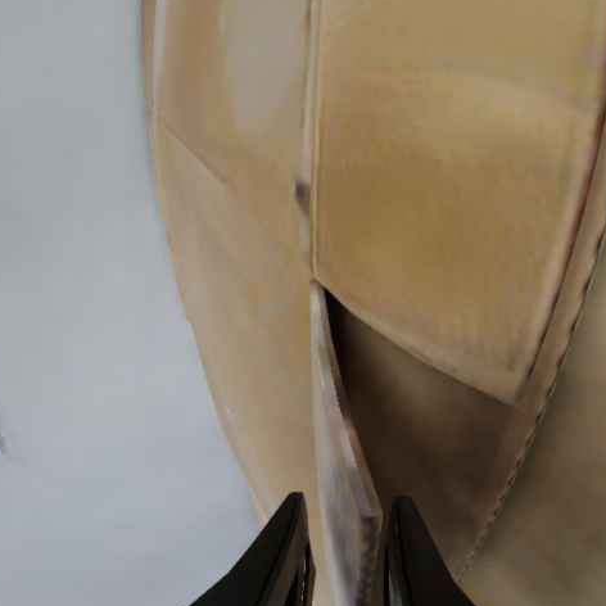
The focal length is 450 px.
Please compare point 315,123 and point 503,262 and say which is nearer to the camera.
Between point 315,123 and point 503,262, the one closer to the camera is point 503,262.
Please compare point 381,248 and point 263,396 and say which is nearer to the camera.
Between point 381,248 and point 263,396, the one closer to the camera is point 381,248.
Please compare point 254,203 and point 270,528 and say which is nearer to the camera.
Between point 254,203 and point 270,528, the one closer to the camera is point 270,528.
